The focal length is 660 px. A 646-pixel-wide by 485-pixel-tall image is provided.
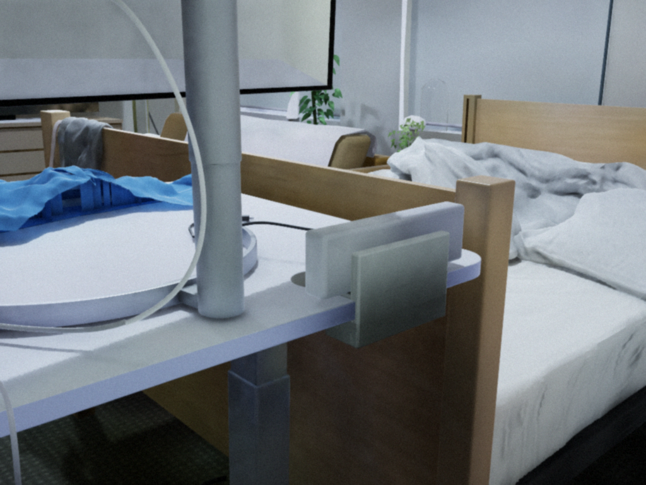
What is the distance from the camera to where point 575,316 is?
56.10 inches

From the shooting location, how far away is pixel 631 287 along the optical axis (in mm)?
1520

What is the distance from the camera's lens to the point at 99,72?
0.592 metres

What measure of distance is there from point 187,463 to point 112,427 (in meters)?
0.346

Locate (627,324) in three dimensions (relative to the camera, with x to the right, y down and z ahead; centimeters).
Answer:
(64.0, 17.3, 139.7)

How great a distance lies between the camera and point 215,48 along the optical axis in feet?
1.787

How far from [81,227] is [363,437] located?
60.2 centimetres

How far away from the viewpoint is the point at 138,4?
1.950ft

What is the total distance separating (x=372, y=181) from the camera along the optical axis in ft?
3.473

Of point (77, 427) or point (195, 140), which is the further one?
point (77, 427)

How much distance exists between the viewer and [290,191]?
1.219 metres

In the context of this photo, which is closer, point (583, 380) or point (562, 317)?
point (583, 380)

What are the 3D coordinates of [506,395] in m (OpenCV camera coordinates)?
(0.305, 0.254, 1.107)

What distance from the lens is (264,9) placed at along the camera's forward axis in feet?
2.343

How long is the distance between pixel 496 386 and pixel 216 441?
0.836m

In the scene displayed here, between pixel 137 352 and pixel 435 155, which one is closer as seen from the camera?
pixel 137 352

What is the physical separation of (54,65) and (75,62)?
18 mm
